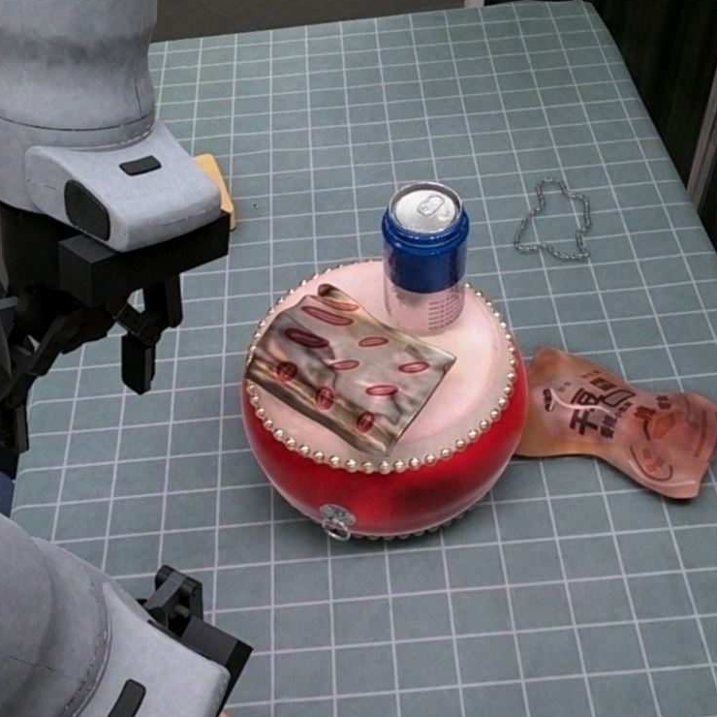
- the spot at (x=419, y=474) depth value (inches): 28.1
- 3D distance between the bead chain at (x=546, y=179) and the snack packet at (x=392, y=371) (inches): 18.1
- direct distance the brown snack bag at (x=594, y=401)–the spot at (x=419, y=474) (inches): 8.4
- sensor-to-brown snack bag at (x=594, y=401) distance (inches): 33.1
